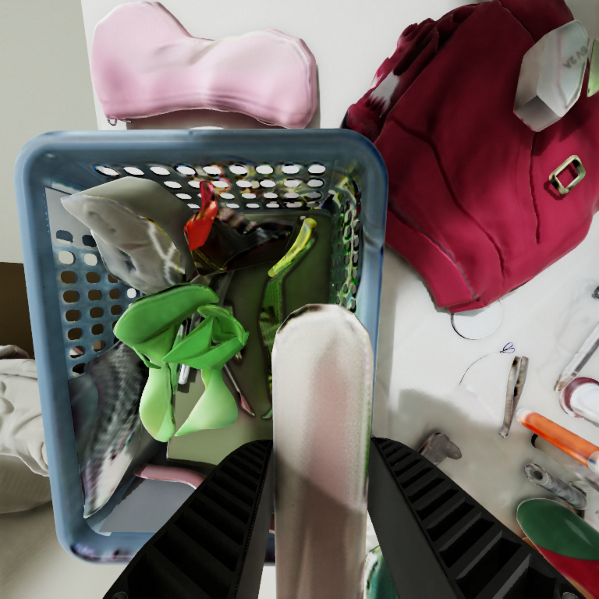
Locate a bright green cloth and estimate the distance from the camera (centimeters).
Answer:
(147, 313), 12.9 centimeters

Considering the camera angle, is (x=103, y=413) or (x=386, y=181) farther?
(x=103, y=413)

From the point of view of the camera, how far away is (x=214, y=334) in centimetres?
14.7

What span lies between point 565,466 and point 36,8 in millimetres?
1891

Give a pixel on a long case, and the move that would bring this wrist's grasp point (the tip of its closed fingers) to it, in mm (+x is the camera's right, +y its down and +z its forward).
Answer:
(333, 488), offset (4, 1, -11)

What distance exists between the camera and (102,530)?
14.1 cm

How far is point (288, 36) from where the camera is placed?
6.33 inches

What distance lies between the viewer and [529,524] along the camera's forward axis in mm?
197

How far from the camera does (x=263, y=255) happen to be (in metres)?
0.14

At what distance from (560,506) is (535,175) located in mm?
338

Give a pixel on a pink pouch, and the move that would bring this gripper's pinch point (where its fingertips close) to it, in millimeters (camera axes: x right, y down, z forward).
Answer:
(276, 65), offset (-26, -249, 75)

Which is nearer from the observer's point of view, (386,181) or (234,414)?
(386,181)

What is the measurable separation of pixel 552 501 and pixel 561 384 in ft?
0.45

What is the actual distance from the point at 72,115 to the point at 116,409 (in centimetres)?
130.1

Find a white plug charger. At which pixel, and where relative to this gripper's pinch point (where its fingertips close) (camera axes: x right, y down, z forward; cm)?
(551, 58), offset (15.1, -21.4, 4.4)

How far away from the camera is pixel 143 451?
0.588 ft

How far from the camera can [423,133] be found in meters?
0.14

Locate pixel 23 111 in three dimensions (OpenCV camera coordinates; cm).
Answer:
(-112.7, -76.7, 76.3)

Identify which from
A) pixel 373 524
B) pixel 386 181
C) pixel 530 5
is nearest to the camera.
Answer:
pixel 373 524

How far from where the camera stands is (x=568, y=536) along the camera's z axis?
17.8cm

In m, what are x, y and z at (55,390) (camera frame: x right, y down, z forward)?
(-0.159, 0.059, 0.122)
